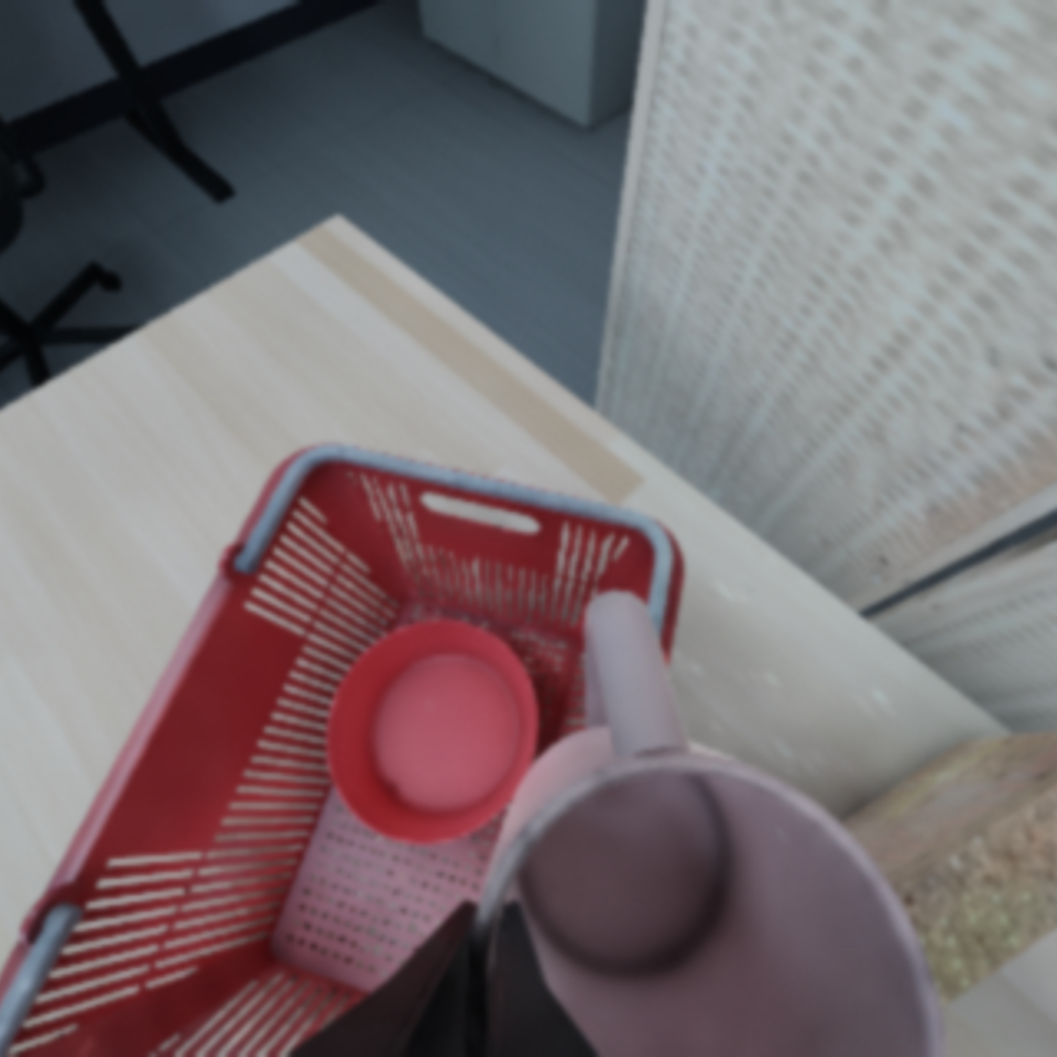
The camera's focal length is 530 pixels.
- Across, is the red bowl at (x=411, y=758) bigger than 0.17 m? Yes or no?
- no
- I'd like the distance from the camera to the red basket at (x=232, y=665).
- 0.245 m
- Distance of the red bowl at (x=411, y=758) from the lens?
- 0.328 m
